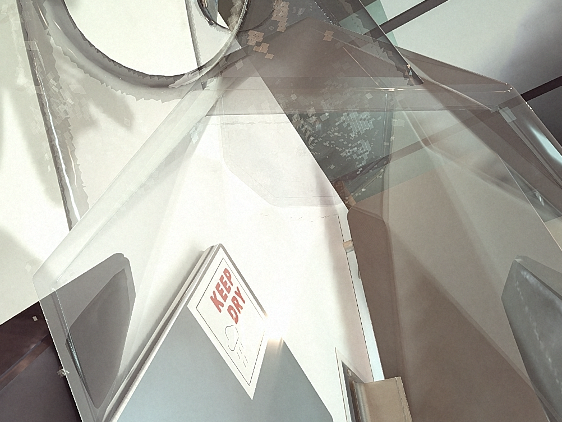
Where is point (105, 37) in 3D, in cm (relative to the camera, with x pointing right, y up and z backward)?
(-15.9, 15.7, -41.0)

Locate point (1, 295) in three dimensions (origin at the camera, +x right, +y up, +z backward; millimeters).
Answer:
(-136, -41, -221)

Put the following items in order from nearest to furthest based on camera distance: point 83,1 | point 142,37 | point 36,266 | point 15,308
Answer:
point 15,308, point 36,266, point 83,1, point 142,37

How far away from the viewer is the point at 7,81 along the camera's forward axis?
0.921 ft

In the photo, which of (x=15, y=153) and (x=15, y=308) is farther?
(x=15, y=153)

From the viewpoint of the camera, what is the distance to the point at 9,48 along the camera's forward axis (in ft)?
0.967

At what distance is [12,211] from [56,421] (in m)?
0.217

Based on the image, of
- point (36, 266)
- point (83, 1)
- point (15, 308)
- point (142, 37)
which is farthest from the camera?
point (142, 37)

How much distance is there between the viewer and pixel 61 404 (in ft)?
0.212

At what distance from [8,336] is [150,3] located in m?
0.556

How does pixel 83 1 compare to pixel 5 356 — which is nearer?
pixel 5 356

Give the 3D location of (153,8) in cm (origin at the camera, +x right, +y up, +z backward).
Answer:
(-15.2, 23.9, -53.8)

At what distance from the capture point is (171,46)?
540mm

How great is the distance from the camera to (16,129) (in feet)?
0.893

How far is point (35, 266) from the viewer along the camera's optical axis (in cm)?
24.5

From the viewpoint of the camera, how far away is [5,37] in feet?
0.967

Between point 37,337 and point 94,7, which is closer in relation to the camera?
point 37,337

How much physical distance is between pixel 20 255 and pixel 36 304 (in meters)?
0.197

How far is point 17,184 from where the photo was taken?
25.6 cm

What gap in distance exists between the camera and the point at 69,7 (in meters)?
0.377

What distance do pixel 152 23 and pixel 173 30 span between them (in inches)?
2.03

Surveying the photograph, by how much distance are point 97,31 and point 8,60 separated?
0.429 ft

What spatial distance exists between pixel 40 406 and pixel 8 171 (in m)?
0.234
